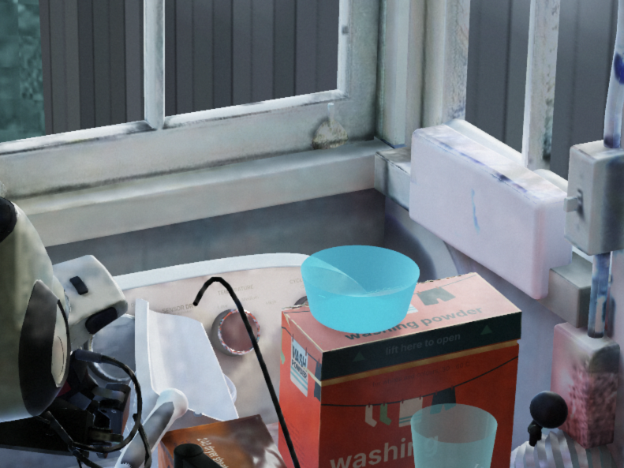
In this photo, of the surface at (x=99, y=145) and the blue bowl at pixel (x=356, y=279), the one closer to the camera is the blue bowl at pixel (x=356, y=279).
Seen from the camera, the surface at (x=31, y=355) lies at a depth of 1.90 metres.
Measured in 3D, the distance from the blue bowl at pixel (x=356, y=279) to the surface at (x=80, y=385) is 0.44 metres.
